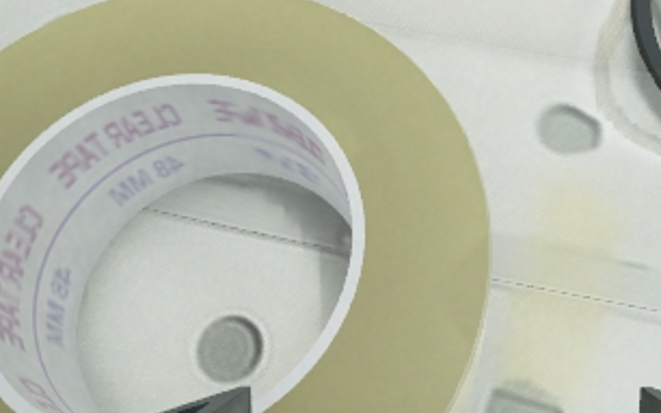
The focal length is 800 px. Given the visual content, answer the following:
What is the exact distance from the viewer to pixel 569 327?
0.20 metres

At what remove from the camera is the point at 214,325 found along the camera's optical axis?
217mm

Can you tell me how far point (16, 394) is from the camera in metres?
0.16

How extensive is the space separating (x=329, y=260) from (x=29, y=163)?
77mm

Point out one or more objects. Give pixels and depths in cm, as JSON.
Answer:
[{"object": "pale yellow tape roll", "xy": [52, 163], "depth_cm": 19.1}]

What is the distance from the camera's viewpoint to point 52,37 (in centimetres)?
19.6

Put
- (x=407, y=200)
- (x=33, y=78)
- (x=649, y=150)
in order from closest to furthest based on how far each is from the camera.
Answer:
(x=407, y=200), (x=33, y=78), (x=649, y=150)

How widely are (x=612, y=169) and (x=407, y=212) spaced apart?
80 mm

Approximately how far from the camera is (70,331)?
0.22 m

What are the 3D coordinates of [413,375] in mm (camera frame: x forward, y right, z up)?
(155, 16, -32)

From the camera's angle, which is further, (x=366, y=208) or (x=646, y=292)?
(x=646, y=292)

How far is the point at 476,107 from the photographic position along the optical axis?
9.03 inches

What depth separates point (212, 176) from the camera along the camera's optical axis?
0.23m

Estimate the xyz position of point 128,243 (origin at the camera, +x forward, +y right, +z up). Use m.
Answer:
(0.229, -0.054, -0.009)

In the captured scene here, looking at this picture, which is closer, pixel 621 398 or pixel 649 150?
pixel 621 398

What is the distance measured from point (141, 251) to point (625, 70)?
147 millimetres

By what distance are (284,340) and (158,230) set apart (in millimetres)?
47

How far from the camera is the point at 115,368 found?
217 mm
